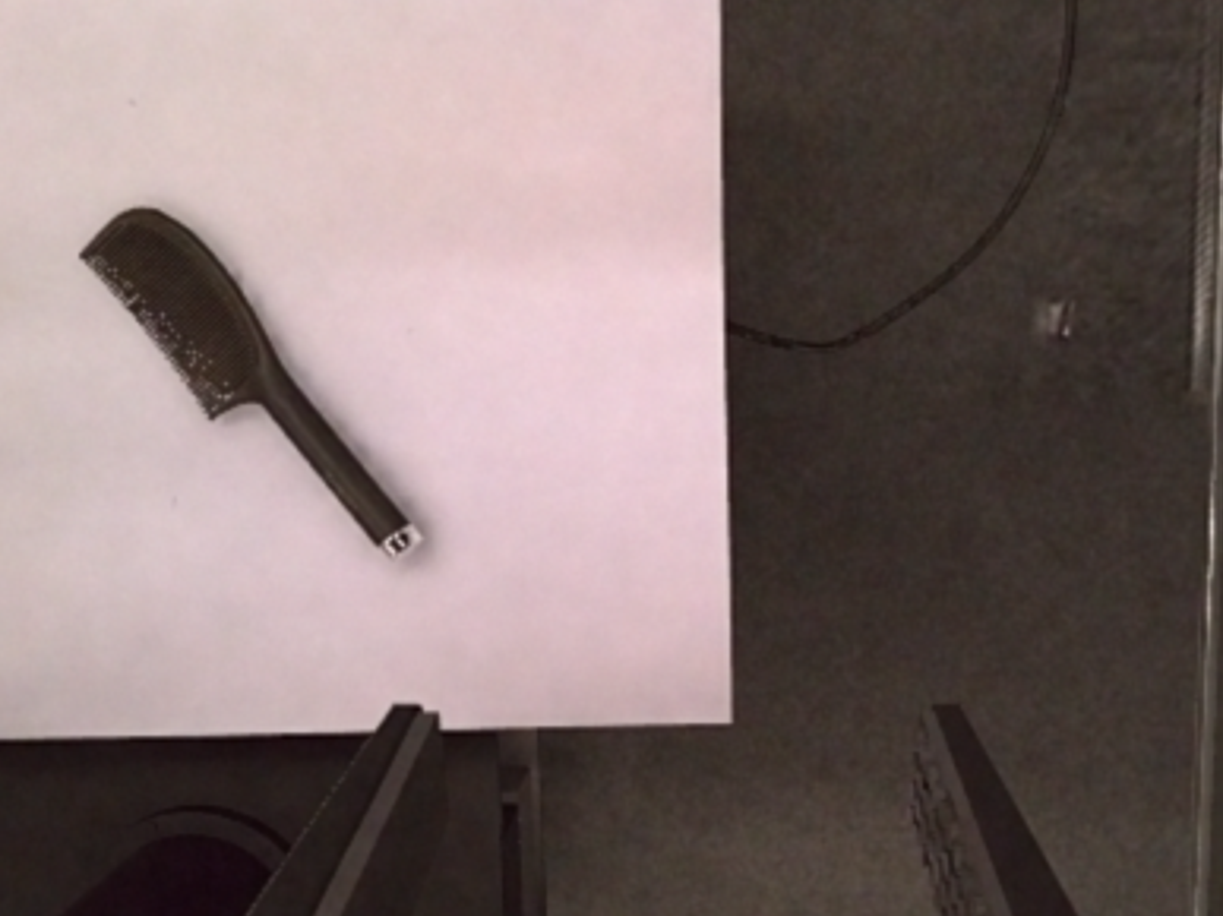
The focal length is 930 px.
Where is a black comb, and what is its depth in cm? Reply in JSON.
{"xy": [169, 260], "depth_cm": 44.8}
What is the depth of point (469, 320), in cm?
45.4
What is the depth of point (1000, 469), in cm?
108.7
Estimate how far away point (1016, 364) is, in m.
1.079
